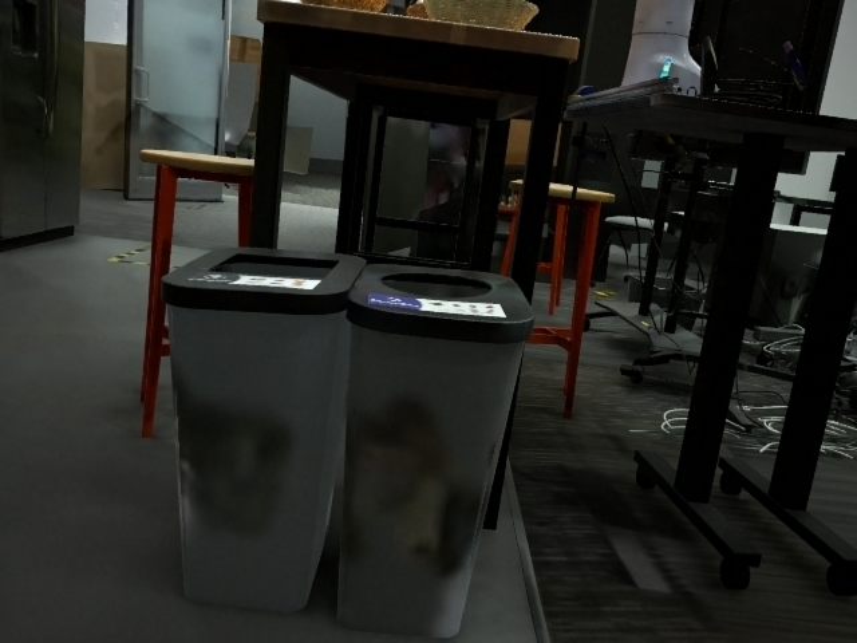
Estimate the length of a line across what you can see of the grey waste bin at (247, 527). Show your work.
True size ≈ 64.8 cm
Opposite edges: (224, 604), (266, 247)
Size in pixels = √((266 - 224)² + (604 - 247)²) = 359 px
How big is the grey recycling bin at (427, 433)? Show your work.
True size ≈ 65.8 cm
Opposite edges: (413, 636), (444, 269)
Size in pixels = √((444 - 413)² + (636 - 269)²) = 368 px
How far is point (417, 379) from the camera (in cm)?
114.5
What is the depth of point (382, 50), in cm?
145.2
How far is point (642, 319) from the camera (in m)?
3.373
